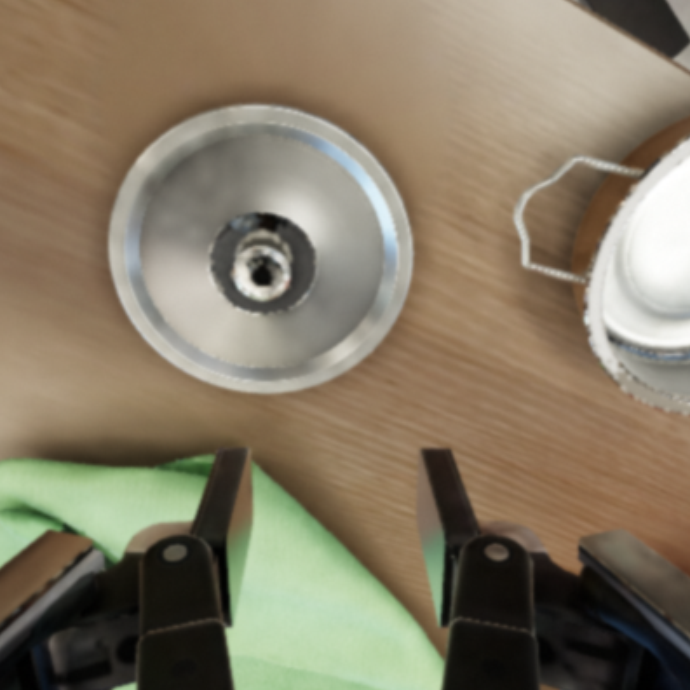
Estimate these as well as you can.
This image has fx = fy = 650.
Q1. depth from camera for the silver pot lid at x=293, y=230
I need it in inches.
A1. ~8.1 inches

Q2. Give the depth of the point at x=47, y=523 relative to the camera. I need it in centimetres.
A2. ~23.0 centimetres

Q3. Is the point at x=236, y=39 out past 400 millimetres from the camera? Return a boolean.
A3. false

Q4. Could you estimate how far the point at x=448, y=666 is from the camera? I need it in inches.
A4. ~3.2 inches

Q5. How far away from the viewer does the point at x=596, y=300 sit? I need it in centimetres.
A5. ~19.5 centimetres

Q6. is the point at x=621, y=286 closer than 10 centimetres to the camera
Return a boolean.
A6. false

